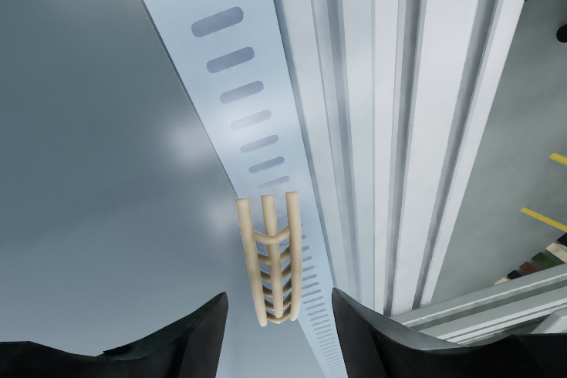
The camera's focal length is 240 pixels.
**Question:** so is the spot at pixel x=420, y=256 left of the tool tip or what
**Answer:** Nope.

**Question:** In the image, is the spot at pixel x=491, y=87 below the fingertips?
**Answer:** Nope.

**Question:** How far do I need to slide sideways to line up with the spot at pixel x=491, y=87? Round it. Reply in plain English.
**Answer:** Something like 10 cm right.

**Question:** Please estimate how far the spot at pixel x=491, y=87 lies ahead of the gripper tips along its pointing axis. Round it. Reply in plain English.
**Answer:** About 4 cm, forward only.

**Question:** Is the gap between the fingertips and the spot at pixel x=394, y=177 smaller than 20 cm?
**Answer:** Yep.

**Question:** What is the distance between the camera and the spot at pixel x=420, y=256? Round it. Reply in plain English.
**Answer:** Roughly 18 cm.

